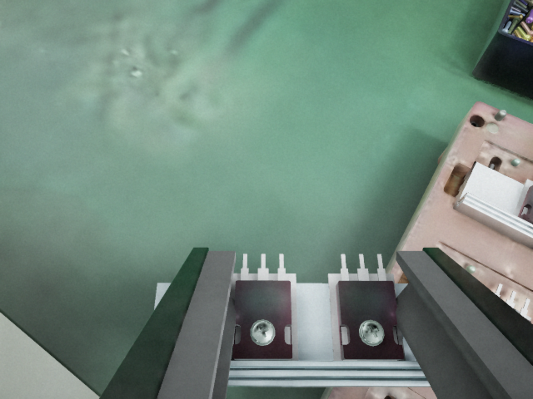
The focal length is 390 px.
Query: is the black tray at <514, 58> on the gripper's right side
True or false?
Result: True
Query: Determine if the end effector, advanced 6 centimetres along its pointing direction, would still be short of the black tray at <514, 58>. True or false?
Result: True
Query: Should the arm shift up or down, in the image from its camera, to be aimed at the black tray at <514, 58>?
Result: Up
